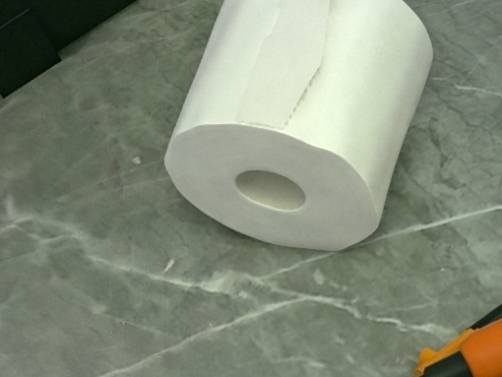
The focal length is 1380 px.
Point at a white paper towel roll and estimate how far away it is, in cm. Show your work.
Location: (331, 116)
Opposite edges: (196, 75), (402, 143)
Span in the image = sqrt((402 - 196)^2 + (143 - 75)^2) = 217 px
True span ≈ 10.5 cm
Distance = focal length * true span / span in the image = 1380 * 10.5 / 217 = 66.8 cm
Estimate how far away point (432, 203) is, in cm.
71.0
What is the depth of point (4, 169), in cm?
79.8
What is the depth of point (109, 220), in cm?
75.8
